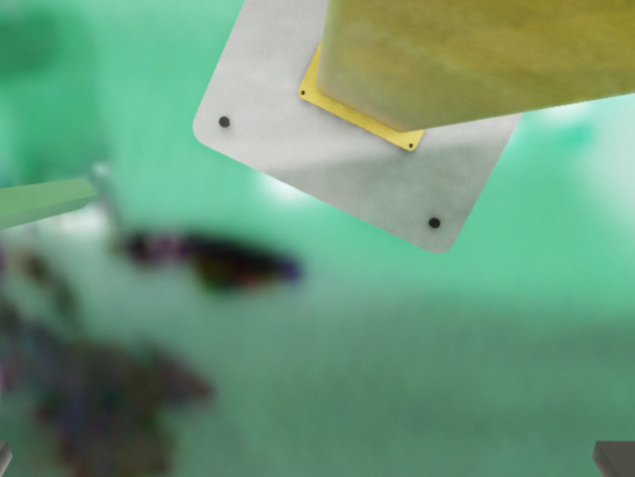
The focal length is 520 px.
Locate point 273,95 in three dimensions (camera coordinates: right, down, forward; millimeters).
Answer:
(-66, -213, 771)

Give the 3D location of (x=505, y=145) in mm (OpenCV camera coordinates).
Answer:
(285, -141, 791)

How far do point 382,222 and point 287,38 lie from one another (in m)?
0.309

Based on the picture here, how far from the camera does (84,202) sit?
794 millimetres

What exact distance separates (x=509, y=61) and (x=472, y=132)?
55.2 centimetres

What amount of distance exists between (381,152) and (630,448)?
741 mm

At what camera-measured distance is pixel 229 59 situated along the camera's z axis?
76.0 centimetres

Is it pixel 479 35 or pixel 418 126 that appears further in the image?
pixel 418 126

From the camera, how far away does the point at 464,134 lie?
2.582ft

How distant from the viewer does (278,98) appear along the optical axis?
0.772 meters

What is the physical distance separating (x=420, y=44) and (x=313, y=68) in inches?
18.90

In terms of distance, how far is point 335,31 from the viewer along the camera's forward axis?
1.199 ft

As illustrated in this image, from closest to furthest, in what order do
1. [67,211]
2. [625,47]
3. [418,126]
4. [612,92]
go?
[625,47] → [612,92] → [418,126] → [67,211]

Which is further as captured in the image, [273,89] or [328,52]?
[273,89]

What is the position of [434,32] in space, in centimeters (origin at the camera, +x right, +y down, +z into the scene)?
(6.0, -10.6, 26.8)

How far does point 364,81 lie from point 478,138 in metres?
0.355

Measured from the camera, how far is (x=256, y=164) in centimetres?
78.7

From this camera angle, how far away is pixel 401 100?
1.646ft

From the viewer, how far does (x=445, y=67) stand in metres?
0.320

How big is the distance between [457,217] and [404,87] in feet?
1.347

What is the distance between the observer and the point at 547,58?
232 millimetres

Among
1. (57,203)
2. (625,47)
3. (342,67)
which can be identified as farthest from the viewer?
(57,203)

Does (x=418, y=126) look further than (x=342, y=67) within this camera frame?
Yes
